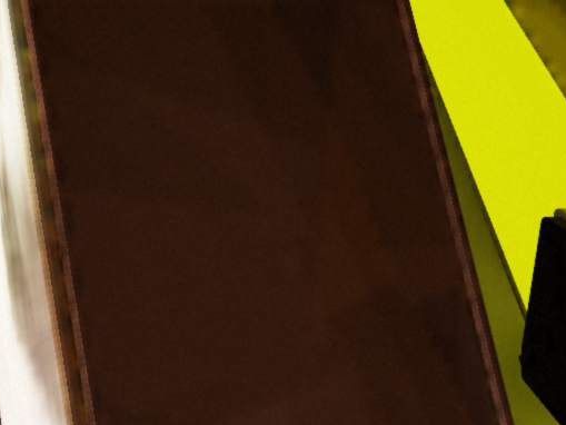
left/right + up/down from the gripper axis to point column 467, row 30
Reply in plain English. You'd move 4.3 cm right and 3.2 cm up.
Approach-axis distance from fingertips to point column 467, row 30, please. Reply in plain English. About 4.5 cm, forward only.
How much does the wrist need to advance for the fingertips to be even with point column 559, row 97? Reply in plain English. Roughly 2.5 cm.
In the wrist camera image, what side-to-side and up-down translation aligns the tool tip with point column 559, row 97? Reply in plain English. Shift 5.2 cm right and 2.3 cm up.
